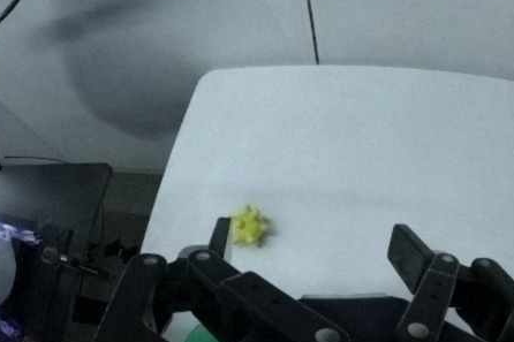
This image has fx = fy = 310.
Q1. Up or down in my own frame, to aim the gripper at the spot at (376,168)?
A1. down

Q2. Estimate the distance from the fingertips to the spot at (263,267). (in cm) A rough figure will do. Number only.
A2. 37

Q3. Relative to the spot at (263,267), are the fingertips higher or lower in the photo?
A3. higher

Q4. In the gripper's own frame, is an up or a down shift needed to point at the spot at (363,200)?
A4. down

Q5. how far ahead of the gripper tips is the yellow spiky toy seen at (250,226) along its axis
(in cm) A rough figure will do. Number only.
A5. 30

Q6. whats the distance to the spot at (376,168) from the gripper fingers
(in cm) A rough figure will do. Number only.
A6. 43

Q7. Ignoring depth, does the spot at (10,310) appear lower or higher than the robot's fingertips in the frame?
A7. lower

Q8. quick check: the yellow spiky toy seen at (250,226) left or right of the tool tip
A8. left

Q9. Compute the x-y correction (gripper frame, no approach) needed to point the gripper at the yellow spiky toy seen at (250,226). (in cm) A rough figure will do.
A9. left: 5; down: 14

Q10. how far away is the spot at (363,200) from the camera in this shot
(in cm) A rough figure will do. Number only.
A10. 53

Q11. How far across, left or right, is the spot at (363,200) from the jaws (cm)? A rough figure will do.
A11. right: 15

